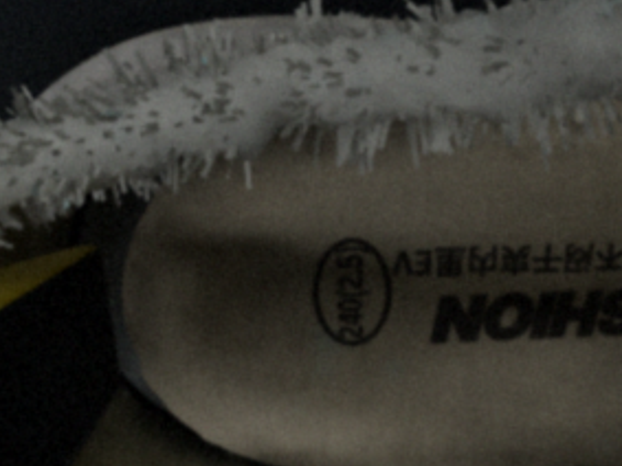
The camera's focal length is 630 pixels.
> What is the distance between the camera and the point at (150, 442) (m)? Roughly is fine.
About 0.11 meters from the camera.
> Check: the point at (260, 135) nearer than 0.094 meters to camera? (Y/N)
Y
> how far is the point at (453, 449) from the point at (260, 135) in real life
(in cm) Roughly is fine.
They're about 7 centimeters apart.
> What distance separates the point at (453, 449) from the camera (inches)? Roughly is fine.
Roughly 4 inches from the viewpoint.
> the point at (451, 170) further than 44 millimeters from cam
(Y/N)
Y
